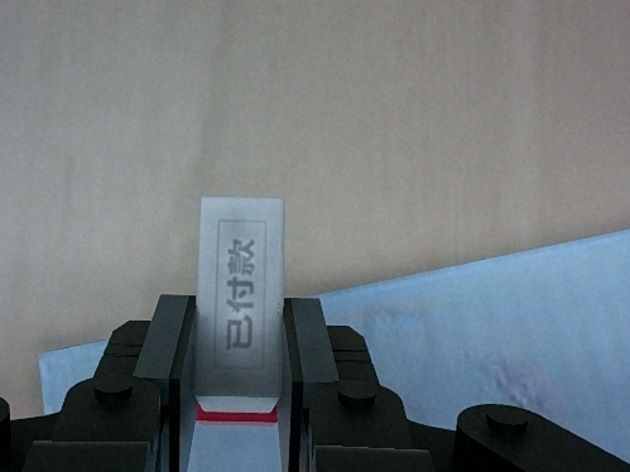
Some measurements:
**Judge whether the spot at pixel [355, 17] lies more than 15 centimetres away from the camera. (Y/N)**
Y

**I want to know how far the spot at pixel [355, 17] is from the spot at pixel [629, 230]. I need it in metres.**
0.099

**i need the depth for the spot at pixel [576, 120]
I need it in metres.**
0.265

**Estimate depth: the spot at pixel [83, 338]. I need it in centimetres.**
24.3

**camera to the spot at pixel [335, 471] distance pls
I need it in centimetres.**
9.0

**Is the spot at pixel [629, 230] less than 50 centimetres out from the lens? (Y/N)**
Y

